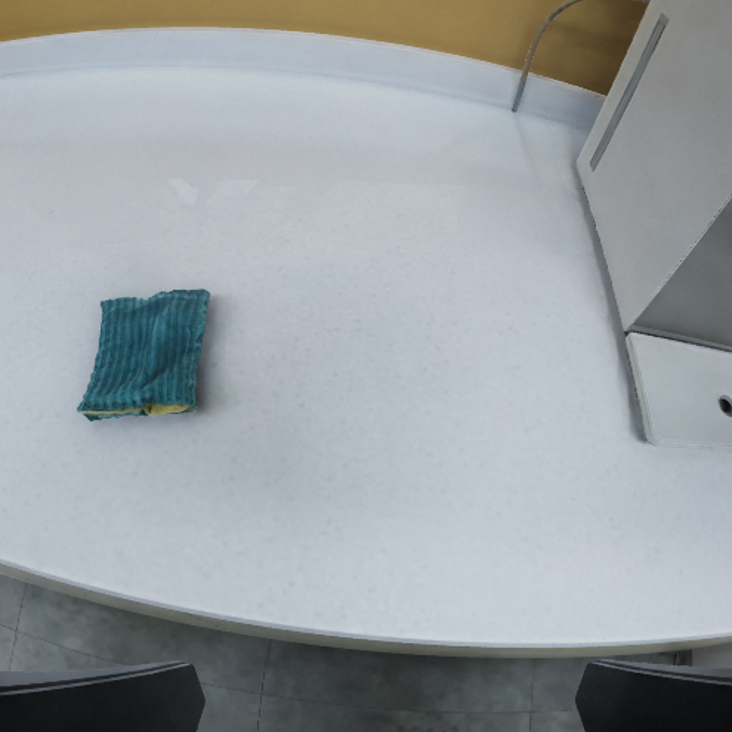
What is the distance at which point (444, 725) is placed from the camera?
93.6 cm

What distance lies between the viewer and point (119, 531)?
0.960 feet

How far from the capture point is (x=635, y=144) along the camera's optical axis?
1.304 feet

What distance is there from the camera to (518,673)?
100.7cm

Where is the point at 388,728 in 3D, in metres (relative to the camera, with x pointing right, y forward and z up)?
(0.040, 0.924, -0.756)

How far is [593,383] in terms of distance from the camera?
39.2 cm

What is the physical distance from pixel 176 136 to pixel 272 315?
10.52 inches

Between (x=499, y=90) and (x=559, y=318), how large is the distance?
35.2 centimetres

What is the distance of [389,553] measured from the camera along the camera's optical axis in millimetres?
307

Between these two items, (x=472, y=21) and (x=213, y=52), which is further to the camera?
(x=213, y=52)

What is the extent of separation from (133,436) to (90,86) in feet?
1.666

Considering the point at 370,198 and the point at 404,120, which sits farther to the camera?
the point at 404,120

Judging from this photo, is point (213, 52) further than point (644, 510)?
Yes

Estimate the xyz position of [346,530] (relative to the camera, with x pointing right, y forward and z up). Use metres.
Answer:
(-0.012, 0.312, -0.100)

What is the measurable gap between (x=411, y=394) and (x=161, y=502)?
183mm

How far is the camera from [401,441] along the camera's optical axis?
1.141 ft

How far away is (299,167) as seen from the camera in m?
0.487

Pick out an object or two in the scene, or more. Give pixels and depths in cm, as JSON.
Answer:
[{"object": "white rectangular slab", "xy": [675, 400], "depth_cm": 36.3}, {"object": "teal sponge", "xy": [161, 368], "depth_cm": 33.0}, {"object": "thin grey cord", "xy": [553, 15], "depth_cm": 46.0}]
